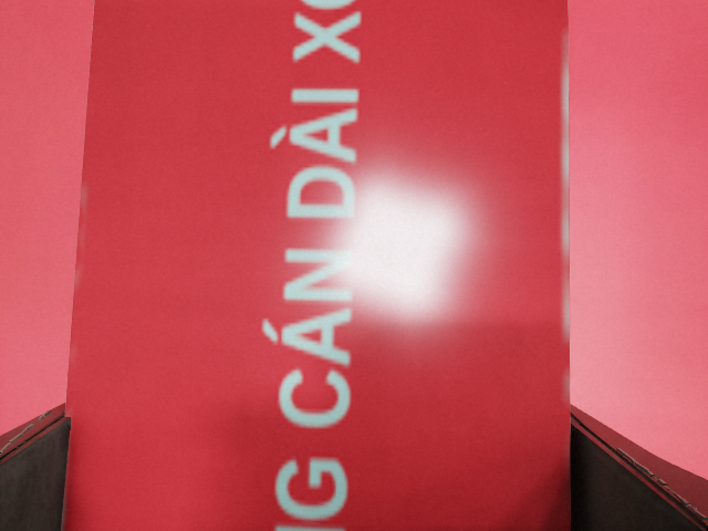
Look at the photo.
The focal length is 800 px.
Is the gap between the camera and the point at (345, 283) smaller than 5 cm?
No
How far is the point at (407, 173) away from the point at (121, 215) (cm)? Reply in plain English.
Estimated: 4.8 cm.
Range to the point at (407, 173) (cm)? Reply in plain English.
Roughly 12.9 cm.
Can you tell how far the point at (225, 125) is from the camera (cm)? Reply in plain English.
The depth is 13.2 cm.
how far away is the point at (168, 206) from the camera in this shot
(in cm) Reply in plain English.
It's roughly 13.1 cm from the lens.
Report the point-to-point distance between the point at (168, 206) and the point at (225, 125). (in cm) Reply in plain English.
Estimated: 1.6 cm.
